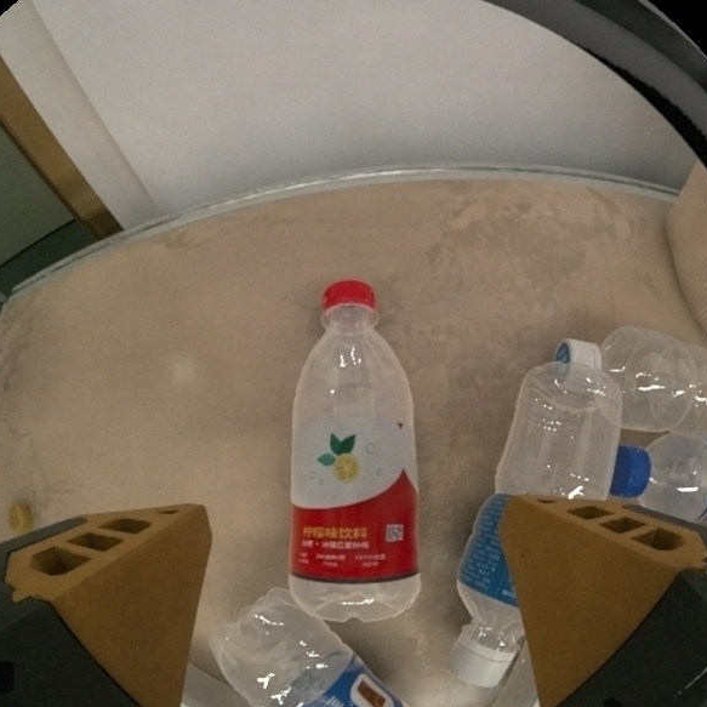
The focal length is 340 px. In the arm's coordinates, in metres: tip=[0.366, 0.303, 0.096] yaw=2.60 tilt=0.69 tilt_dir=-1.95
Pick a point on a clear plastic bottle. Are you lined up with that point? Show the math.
Clear plastic bottle: pixel (335, 520)
Spot straight below the gripper: (364, 519)
Gap right in the image ≈ -0.011 m
Gap up in the image ≈ -0.001 m
Image right, in the arm's axes = (cos(yaw), sin(yaw)) = (cos(2.60), sin(2.60)) = (-0.857, 0.516)
Image up, in the arm's axes = (-sin(yaw), cos(yaw)) = (-0.516, -0.857)
Move = gap right · image right + gap up · image up = -0.011 · (-0.857, 0.516) + (-0.001) · (-0.516, -0.857) = (0.010, -0.005) m
New position = tip + move = (0.366, 0.303) + (0.010, -0.005) = (0.376, 0.298) m
Length of the move = √(0.010² + (-0.005)²) = 0.011 m
Lined up (within 0.02 m)? 0.011 < 0.02, so yes
